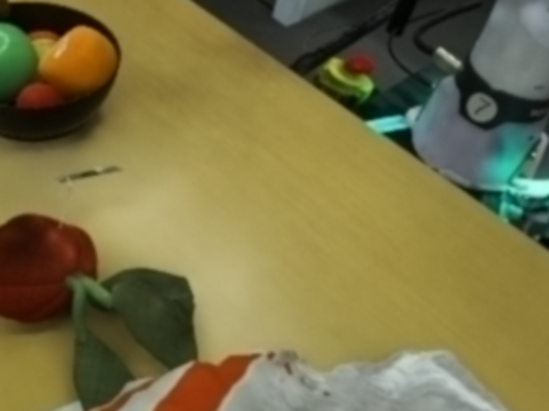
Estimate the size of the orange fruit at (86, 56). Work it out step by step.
Real size ≈ 6.8 cm
Edges: (54, 89), (106, 37)
Apparent size = √((106 - 54)² + (89 - 37)²) = 74 px
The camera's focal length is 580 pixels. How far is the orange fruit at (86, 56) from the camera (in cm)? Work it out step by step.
Depth = focal length · real size / apparent size = 580 · 6.8 / 74 = 53.3 cm
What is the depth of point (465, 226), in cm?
59.5
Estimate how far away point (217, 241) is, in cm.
51.8
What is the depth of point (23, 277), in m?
0.389
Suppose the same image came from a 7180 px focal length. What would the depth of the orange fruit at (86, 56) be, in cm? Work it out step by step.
Depth = focal length · real size / apparent size = 7180 · 6.8 / 74 = 659.8 cm
